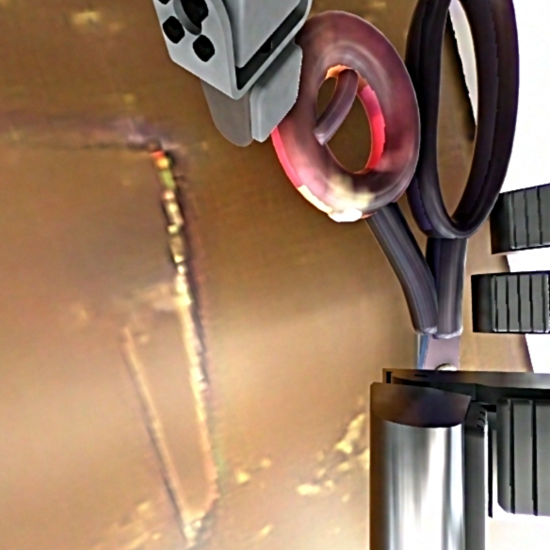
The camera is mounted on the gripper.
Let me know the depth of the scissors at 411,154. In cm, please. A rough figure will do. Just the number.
11
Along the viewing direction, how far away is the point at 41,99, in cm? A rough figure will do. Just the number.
12
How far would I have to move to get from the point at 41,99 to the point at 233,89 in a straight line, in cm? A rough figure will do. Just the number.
9
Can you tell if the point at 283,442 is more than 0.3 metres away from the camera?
No
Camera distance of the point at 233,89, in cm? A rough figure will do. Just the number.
8
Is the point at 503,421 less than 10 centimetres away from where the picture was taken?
Yes
